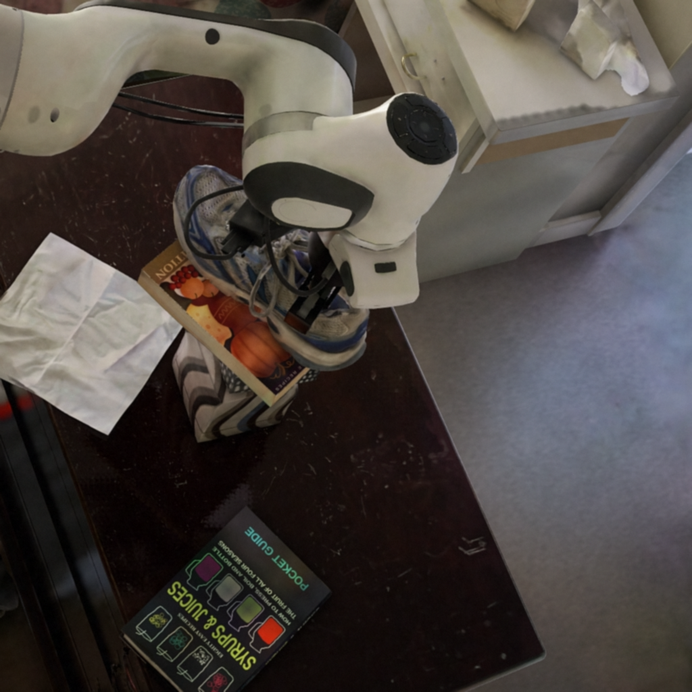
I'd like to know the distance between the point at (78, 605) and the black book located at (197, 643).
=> About 0.40 m.
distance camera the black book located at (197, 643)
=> About 1.69 m.
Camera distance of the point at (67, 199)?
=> About 1.90 m.
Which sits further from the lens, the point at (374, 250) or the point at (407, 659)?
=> The point at (407, 659).
